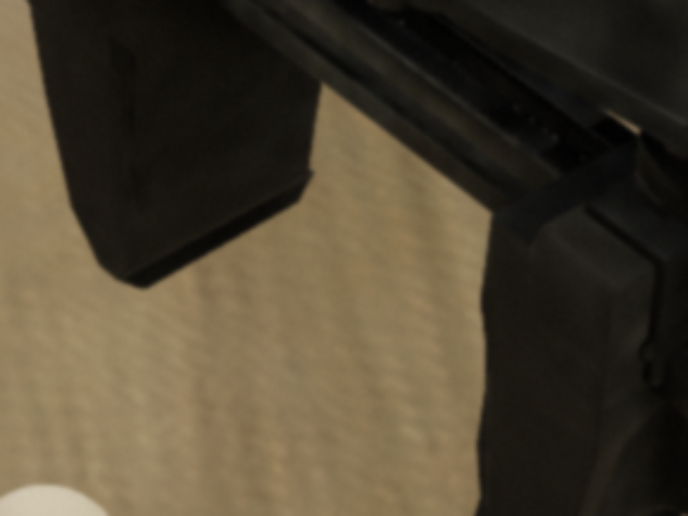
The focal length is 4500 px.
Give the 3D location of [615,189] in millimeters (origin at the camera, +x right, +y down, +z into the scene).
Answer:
(23, -6, 388)

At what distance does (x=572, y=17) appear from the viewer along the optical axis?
0.384 meters

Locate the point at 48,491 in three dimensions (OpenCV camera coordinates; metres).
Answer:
(-0.038, 0.030, 0.576)

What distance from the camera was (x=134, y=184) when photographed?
44.1cm

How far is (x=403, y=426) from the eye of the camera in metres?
0.673

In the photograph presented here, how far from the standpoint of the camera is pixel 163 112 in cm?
43.7

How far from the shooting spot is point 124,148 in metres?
0.438

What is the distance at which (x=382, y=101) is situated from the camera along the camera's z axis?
413mm

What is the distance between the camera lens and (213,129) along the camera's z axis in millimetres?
445

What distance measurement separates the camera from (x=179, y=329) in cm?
68.8

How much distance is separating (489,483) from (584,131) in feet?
0.114

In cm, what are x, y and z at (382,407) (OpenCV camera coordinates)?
(0.6, 2.2, 67.6)

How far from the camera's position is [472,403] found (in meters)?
0.677
